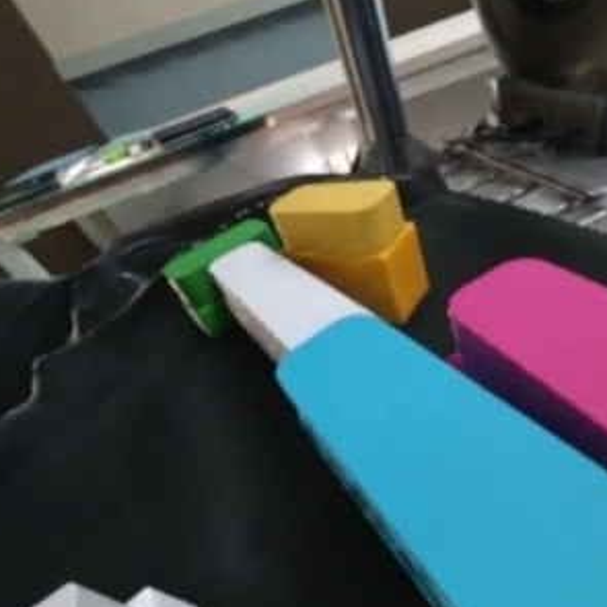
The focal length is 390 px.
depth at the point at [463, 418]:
2.5 in.
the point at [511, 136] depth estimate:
9.6 in.
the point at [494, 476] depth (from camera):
2.1 in.
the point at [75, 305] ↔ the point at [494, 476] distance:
11.8 in.
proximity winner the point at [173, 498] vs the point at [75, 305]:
The point at [173, 498].
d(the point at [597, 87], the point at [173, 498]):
12.1 in.
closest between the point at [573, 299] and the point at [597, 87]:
The point at [573, 299].
